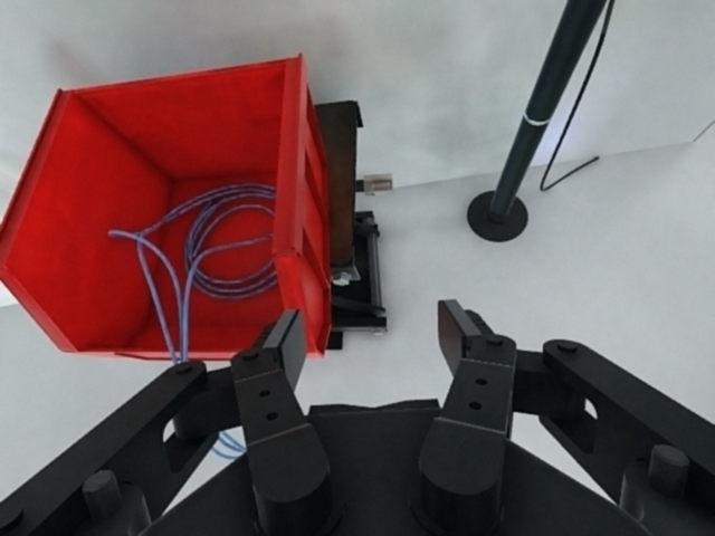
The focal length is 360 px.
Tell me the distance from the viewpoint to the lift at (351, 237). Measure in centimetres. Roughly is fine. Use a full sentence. The estimated depth of the lift at (351, 237) from the camera is 36 cm.
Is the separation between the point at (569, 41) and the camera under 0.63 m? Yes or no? yes
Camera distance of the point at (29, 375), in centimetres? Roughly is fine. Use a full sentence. The point at (29, 375) sits 70 cm from the camera.
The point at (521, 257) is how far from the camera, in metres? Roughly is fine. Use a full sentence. The camera is separated from the point at (521, 257) by 0.65 m.
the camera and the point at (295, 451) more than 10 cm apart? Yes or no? no
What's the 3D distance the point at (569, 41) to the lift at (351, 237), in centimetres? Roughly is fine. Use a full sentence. Measured point to point, the point at (569, 41) and the lift at (351, 237) are 28 cm apart.
